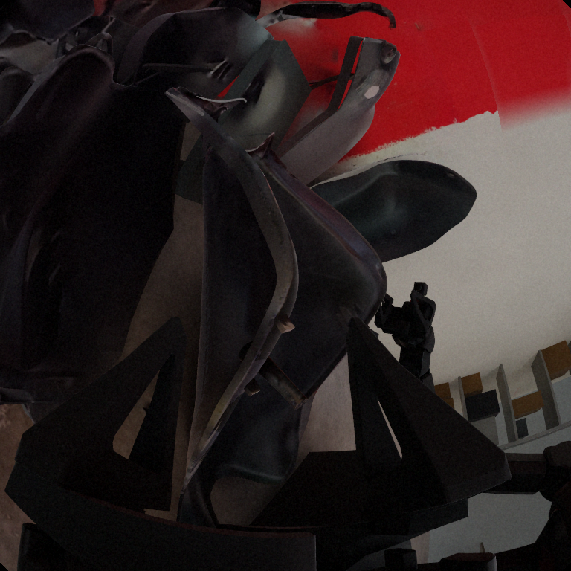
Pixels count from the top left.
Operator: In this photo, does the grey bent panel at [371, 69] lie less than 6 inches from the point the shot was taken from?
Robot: Nope.
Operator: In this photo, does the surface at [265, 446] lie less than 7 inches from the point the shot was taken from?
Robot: Nope.
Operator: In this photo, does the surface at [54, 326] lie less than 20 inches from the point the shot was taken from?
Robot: Yep.
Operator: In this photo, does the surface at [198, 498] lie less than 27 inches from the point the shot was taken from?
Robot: Yep.
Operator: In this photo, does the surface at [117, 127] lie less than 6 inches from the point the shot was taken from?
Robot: Nope.
